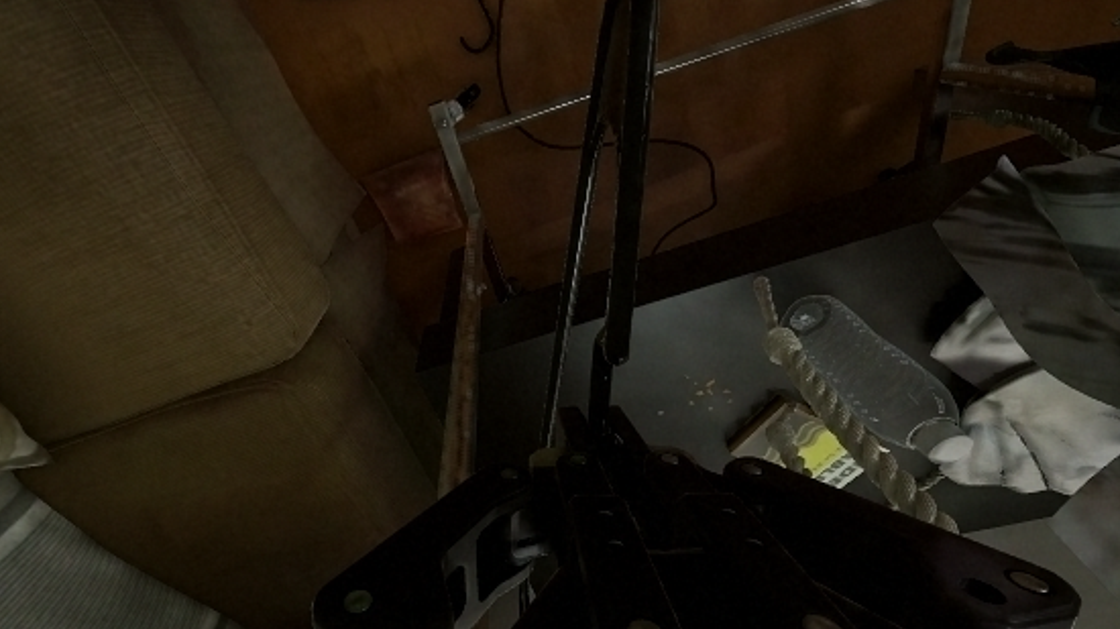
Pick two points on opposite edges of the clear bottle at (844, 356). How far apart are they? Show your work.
Actual size ~ 16.3 cm
Opposite edges: (787, 311), (926, 422)
Apparent size = sqrt((926 - 787)**2 + (422 - 311)**2) = 178 px
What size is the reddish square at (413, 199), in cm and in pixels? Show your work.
Actual size ~ 13.1 cm
Opposite edges: (400, 163), (427, 235)
Apparent size = sqrt((427 - 400)**2 + (235 - 163)**2) = 77 px
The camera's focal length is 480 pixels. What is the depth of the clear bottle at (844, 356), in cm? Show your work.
Depth = focal length * actual size / apparent size = 480 * 16.3 / 178 = 44.0 cm
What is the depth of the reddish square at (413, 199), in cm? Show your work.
Depth = focal length * actual size / apparent size = 480 * 13.1 / 77 = 81.7 cm
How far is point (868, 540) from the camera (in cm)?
9.7
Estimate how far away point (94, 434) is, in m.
0.587
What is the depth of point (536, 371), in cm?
54.8
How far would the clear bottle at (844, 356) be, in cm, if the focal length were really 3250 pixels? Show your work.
Depth = focal length * actual size / apparent size = 3250 * 16.3 / 178 = 297.6 cm
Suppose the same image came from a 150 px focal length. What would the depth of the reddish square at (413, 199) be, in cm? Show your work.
Depth = focal length * actual size / apparent size = 150 * 13.1 / 77 = 25.5 cm
